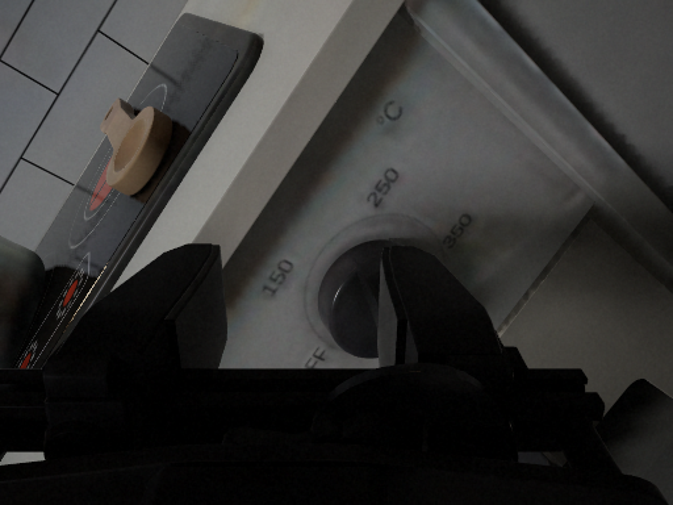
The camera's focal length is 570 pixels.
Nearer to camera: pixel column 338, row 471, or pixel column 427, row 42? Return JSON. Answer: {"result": "pixel column 338, row 471"}
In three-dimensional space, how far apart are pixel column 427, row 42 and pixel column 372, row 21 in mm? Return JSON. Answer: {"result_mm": 25}
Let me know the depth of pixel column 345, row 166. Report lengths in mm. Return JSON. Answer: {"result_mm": 170}
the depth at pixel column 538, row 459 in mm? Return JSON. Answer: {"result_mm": 231}
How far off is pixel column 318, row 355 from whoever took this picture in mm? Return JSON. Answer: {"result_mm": 196}
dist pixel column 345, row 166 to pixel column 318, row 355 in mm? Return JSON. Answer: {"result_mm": 67}
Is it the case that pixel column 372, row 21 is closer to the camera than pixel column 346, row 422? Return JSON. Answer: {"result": false}
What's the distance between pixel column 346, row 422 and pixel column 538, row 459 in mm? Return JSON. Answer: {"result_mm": 188}
